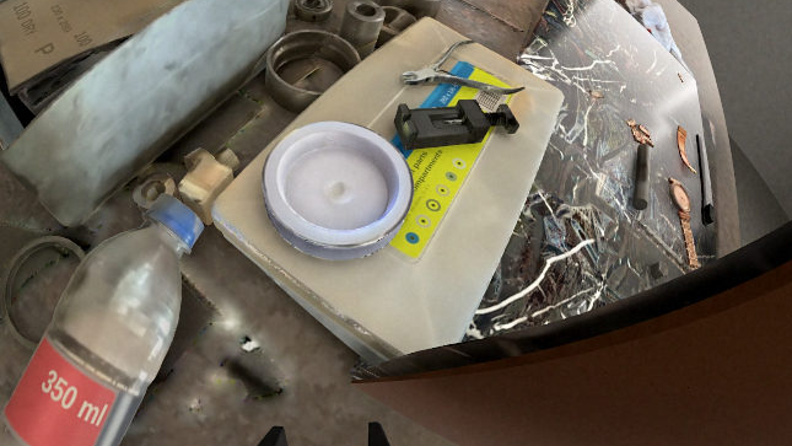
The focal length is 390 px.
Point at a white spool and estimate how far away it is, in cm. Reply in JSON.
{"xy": [366, 200], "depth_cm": 20.2}
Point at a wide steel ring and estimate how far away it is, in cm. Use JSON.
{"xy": [296, 48], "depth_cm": 30.5}
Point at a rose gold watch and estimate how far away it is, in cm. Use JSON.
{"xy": [675, 193], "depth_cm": 35.4}
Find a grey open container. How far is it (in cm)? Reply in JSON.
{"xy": [190, 44], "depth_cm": 20.1}
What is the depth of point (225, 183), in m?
0.220
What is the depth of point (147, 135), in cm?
21.3
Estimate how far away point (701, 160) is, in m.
0.412
